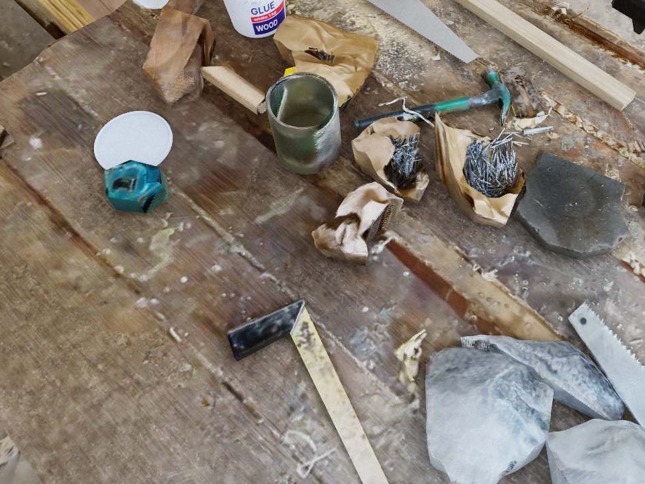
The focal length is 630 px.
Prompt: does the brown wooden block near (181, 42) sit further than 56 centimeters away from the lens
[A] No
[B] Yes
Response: [B]

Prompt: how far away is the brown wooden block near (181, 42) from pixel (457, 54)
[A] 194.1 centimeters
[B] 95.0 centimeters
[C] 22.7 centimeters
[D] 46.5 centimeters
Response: [D]

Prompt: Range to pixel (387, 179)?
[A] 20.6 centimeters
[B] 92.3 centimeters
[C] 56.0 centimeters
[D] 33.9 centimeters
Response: [B]

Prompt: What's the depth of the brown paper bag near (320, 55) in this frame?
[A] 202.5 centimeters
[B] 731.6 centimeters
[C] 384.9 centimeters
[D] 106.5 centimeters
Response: [D]

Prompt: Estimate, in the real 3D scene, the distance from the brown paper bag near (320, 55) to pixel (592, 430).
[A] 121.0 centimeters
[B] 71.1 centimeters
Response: [B]

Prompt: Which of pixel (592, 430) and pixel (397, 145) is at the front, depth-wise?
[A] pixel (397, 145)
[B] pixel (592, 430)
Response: [B]

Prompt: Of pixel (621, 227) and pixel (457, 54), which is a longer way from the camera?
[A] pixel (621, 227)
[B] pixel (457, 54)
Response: [B]

